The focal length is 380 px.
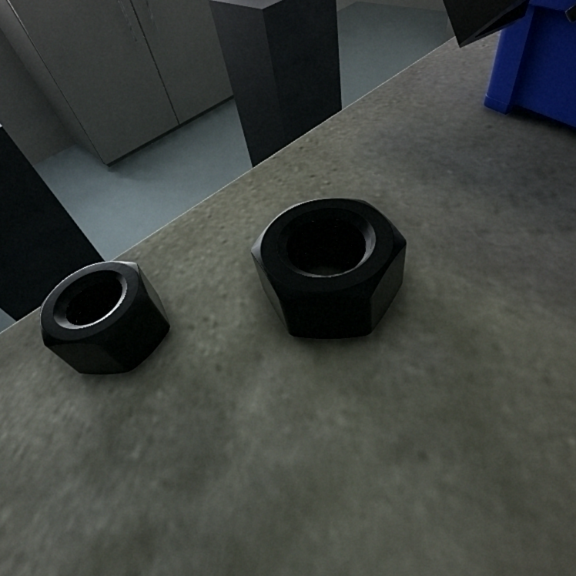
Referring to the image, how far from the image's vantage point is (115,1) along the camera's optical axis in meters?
1.45

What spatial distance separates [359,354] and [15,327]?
0.17 metres

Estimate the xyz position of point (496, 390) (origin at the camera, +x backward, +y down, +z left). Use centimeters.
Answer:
(-13.1, 3.5, -7.1)

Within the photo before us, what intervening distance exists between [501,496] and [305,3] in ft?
2.16

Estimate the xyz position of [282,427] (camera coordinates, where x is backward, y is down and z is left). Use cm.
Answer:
(-13.5, 4.9, 0.2)

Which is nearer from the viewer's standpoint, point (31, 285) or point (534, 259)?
point (534, 259)

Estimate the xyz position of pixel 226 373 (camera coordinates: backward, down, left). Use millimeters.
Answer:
(-152, 34, 25)

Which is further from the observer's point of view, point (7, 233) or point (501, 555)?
point (7, 233)

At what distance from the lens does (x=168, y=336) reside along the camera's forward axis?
0.552 ft

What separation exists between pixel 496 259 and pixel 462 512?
0.338 feet

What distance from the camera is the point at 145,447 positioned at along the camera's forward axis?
5.44 inches

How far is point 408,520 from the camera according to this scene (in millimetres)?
112

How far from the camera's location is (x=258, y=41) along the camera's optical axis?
22.57 inches

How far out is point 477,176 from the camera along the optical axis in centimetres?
20.3

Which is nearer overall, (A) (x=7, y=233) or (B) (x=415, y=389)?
(B) (x=415, y=389)

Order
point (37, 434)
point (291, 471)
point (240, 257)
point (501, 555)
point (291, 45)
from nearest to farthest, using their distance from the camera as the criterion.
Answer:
point (501, 555)
point (291, 471)
point (37, 434)
point (240, 257)
point (291, 45)

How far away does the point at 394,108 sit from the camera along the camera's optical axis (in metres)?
0.26

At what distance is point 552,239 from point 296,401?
13.2 centimetres

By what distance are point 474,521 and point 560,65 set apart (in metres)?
0.22

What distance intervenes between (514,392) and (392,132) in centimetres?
17.5

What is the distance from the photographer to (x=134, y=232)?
1442mm

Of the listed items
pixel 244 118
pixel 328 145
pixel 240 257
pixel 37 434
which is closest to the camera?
pixel 37 434

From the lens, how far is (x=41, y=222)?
1.593 ft
